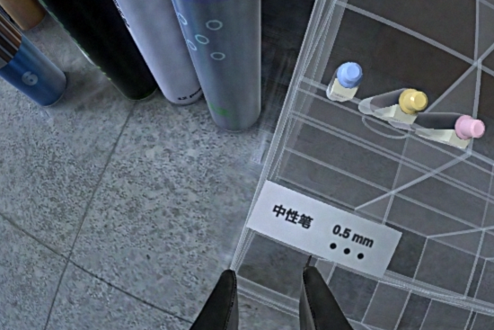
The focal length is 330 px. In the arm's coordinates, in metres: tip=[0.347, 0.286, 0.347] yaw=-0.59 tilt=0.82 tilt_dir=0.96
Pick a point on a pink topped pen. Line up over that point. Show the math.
Pink topped pen: at (454, 130)
Where the gripper would land: (261, 255)
Offset right in the picture ≈ 0.066 m
Offset up in the picture ≈ 0.048 m
Picture right, in the arm's axes = (cos(yaw), sin(yaw)) = (cos(-0.59), sin(-0.59)) = (0.831, -0.556)
Picture up, in the arm's axes = (-sin(yaw), cos(yaw)) = (0.556, 0.831)
Move = offset right × picture right + offset up × picture up = 0.066 × (0.831, -0.556) + 0.048 × (0.556, 0.831) = (0.082, 0.003) m
New position = tip + move = (0.347, 0.286) + (0.082, 0.003) = (0.429, 0.289) m
Length of the move = √(0.082² + 0.003²) = 0.082 m
Already lined up (within 0.02 m)? 0.082 ≥ 0.02, so no
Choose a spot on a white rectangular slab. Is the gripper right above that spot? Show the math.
White rectangular slab: at (351, 239)
Where the gripper would land: (261, 255)
Offset right in the picture ≈ 0.044 m
Offset up in the picture ≈ 0.014 m
Picture right, in the arm's axes = (cos(yaw), sin(yaw)) = (cos(-0.59), sin(-0.59)) = (0.831, -0.556)
Picture up, in the arm's axes = (-sin(yaw), cos(yaw)) = (0.556, 0.831)
Move = offset right × picture right + offset up × picture up = 0.044 × (0.831, -0.556) + 0.014 × (0.556, 0.831) = (0.044, -0.013) m
New position = tip + move = (0.347, 0.286) + (0.044, -0.013) = (0.391, 0.273) m
Length of the move = √(0.044² + (-0.013)²) = 0.046 m
Lined up (within 0.02 m)? 0.046 ≥ 0.02, so no
